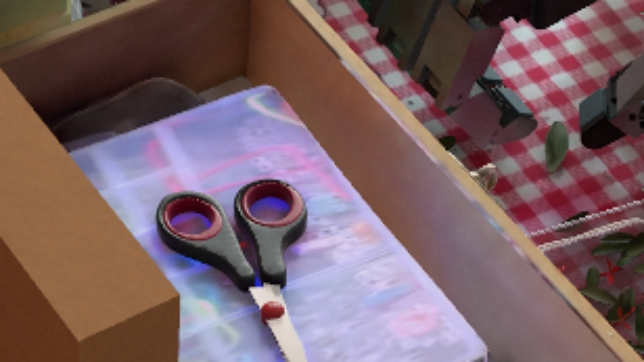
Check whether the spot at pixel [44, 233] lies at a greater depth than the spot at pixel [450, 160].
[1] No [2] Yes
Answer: 1
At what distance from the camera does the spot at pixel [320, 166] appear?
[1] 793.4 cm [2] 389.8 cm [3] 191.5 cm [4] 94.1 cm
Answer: 4
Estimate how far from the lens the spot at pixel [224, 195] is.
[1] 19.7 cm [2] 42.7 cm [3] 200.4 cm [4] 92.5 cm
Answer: 4
